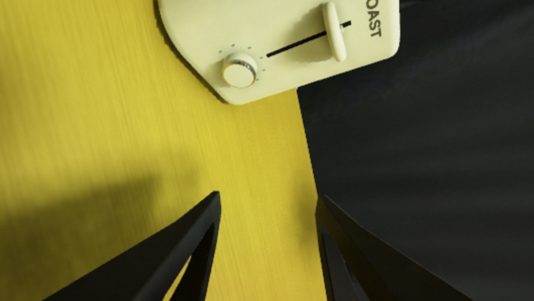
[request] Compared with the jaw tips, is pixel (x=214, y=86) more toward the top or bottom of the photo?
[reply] Top
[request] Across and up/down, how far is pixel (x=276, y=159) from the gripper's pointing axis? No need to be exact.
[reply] Right by 1 centimeter, down by 10 centimeters
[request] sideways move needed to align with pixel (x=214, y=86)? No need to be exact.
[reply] Left by 5 centimeters
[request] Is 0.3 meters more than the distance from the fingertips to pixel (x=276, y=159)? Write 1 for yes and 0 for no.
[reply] 1
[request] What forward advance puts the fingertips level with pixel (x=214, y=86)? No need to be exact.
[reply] Approx. 12 centimeters
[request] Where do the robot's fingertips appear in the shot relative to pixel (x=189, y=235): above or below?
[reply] Above
